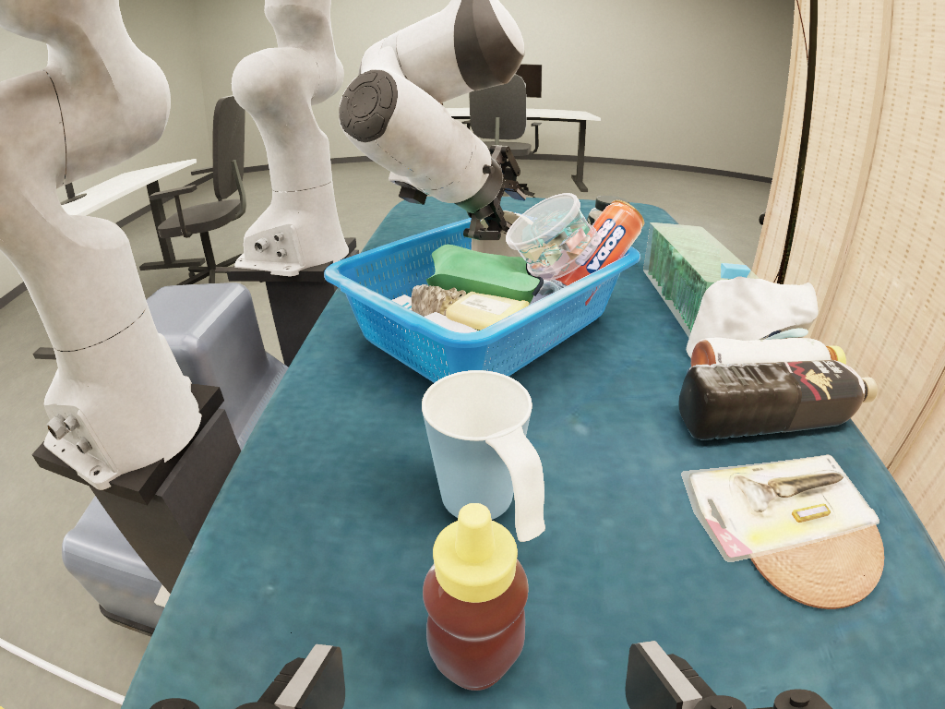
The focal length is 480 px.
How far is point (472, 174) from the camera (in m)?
0.50
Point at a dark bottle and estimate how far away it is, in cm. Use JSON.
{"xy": [711, 404], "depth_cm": 42.3}
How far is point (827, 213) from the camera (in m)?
1.17
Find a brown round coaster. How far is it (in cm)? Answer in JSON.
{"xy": [853, 558], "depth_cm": 30.9}
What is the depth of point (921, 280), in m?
0.79
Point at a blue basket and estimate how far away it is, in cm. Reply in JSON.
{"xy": [526, 326], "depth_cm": 50.4}
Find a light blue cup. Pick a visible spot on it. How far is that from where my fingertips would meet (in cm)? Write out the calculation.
Where the fingertips would meet: pixel (486, 669), depth ≈ 12.5 cm
Light blue cup: pixel (494, 431), depth ≈ 40.6 cm
Forward = object depth - fingertip depth = 40.6 - 12.5 = 28.1 cm
Right of the fingertips ≈ 1.4 cm
Down from the fingertips ≈ -3.0 cm
Distance = √(forward² + right² + down²) = √(28.1² + 1.4² + (-3.0)²) = 28.3 cm
